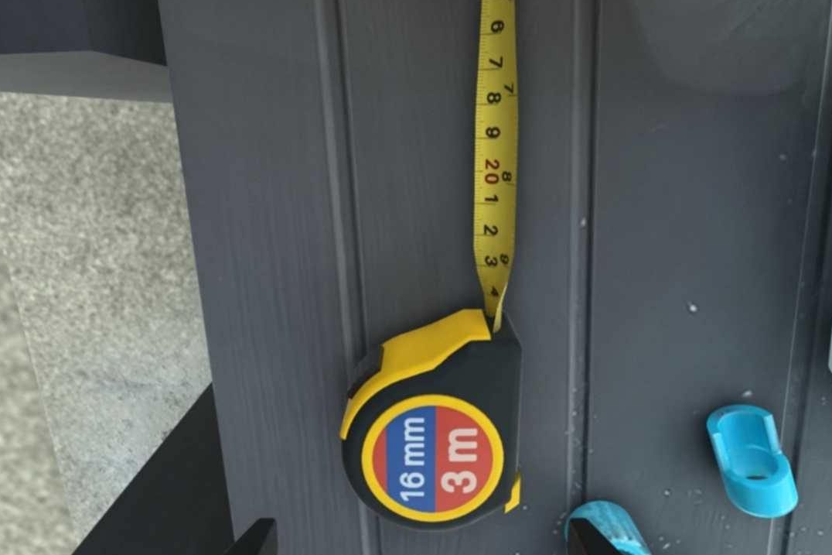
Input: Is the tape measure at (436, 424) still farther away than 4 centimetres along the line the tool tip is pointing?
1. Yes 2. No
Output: 2.
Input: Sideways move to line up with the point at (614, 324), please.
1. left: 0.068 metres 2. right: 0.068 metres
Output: 2.
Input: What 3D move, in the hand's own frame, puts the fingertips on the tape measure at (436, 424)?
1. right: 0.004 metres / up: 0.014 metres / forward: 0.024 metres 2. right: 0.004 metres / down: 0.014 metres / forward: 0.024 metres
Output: 1.
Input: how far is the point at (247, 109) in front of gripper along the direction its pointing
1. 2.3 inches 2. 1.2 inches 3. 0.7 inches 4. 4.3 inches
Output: 1.
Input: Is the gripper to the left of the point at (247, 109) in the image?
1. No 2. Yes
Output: 1.
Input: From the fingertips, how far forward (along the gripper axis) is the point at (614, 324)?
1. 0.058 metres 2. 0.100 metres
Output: 1.
